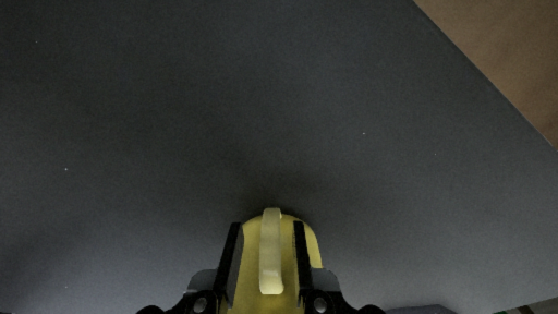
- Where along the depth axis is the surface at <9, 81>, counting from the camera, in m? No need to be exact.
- about 0.11 m
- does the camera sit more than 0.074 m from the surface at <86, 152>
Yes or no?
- yes
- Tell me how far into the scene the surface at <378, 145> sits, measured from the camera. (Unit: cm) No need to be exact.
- about 13 cm
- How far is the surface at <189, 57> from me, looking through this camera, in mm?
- about 100 mm
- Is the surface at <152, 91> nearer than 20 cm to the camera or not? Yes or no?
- yes
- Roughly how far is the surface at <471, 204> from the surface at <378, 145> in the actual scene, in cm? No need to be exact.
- about 13 cm
